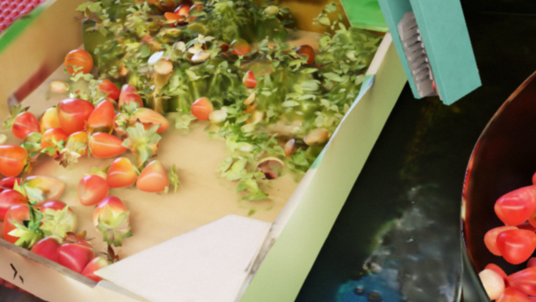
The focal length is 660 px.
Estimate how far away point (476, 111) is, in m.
0.51
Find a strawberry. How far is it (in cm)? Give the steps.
Position in the image: (19, 127)
Opposite edges: (11, 116), (40, 129)
Size in the image = √((40 - 11)² + (129 - 116)²) = 32 px
Real size ≈ 2.8 cm
Distance from the camera = focal length · real size / size in the image = 660 · 2.8 / 32 = 57.7 cm
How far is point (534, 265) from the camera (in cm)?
44.3
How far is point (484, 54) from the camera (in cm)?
55.7
